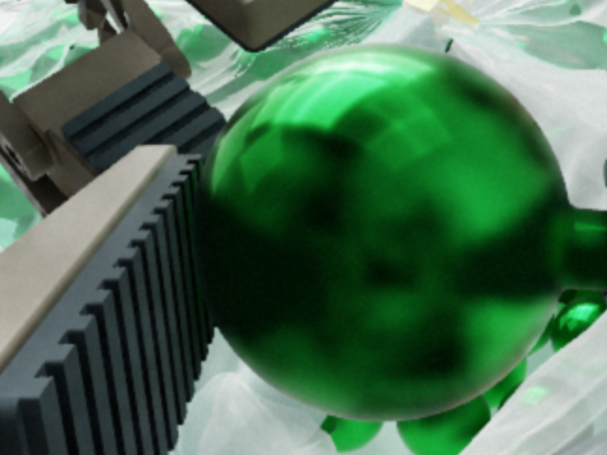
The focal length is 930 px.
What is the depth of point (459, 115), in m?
0.08
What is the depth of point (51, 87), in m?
0.14
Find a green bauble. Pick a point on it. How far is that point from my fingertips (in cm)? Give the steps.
Where the fingertips would meet: at (404, 226), depth ~ 10.2 cm
Green bauble: at (316, 260), depth ~ 7.7 cm
Forward = object depth - fingertip depth = 7.7 - 10.2 = -2.5 cm
Right of the fingertips ~ -0.8 cm
Down from the fingertips ~ 0.4 cm
Distance = sqrt(forward**2 + right**2 + down**2) = sqrt((-2.5)**2 + (-0.8)**2 + 0.4**2) = 2.7 cm
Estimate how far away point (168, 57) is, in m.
0.15
